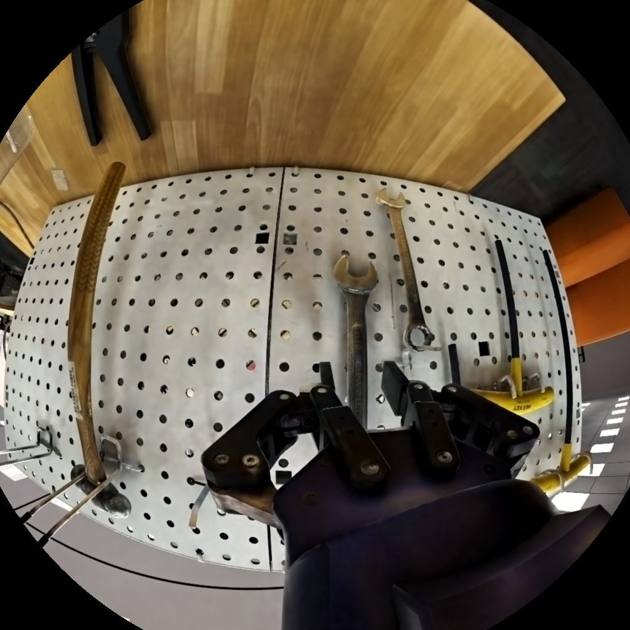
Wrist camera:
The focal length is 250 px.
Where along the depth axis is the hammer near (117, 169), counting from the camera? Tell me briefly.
It's 14.6 cm away.

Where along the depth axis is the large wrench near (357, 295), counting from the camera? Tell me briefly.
It's 18.7 cm away.

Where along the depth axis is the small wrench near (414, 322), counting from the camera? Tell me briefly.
It's 17.4 cm away.

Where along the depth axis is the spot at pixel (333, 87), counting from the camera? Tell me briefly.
It's 15.2 cm away.

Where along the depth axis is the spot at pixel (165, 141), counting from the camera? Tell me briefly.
It's 18.9 cm away.

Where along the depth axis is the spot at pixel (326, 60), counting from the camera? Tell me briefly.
It's 12.6 cm away.

